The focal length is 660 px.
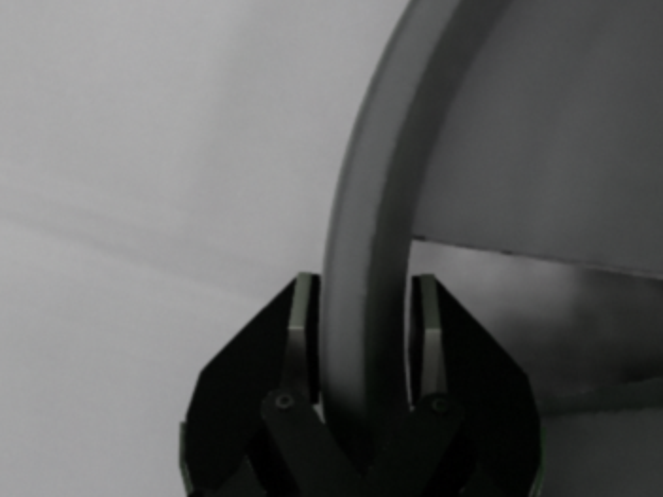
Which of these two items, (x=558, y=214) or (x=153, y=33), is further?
(x=153, y=33)

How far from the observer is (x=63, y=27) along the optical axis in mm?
221

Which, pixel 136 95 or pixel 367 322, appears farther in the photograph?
pixel 136 95

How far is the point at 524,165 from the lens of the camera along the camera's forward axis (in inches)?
5.90

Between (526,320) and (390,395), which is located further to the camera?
(526,320)

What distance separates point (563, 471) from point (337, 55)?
5.34 inches

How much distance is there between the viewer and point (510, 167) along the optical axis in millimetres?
150

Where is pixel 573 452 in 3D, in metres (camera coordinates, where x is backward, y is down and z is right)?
(-0.152, 0.048, 0.057)

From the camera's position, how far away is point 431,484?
0.109 m

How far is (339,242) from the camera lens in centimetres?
13.0

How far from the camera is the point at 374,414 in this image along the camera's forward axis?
137 millimetres

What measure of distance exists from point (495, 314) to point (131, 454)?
5.03 inches

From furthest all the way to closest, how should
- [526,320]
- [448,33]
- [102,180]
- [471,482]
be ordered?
[102,180] > [526,320] > [448,33] > [471,482]

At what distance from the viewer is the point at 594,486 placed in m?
0.151

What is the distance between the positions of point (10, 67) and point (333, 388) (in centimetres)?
16.8

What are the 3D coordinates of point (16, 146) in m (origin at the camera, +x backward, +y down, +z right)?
(-0.226, -0.034, -0.105)

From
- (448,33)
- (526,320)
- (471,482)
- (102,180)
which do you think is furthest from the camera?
(102,180)

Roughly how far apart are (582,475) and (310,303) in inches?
2.99

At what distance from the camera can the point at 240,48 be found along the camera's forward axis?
211mm

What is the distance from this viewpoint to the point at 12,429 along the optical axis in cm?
23.0

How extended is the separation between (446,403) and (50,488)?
0.551 ft

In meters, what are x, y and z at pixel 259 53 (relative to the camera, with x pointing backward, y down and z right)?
(-0.210, -0.062, -0.023)

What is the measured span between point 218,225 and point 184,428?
0.337 feet
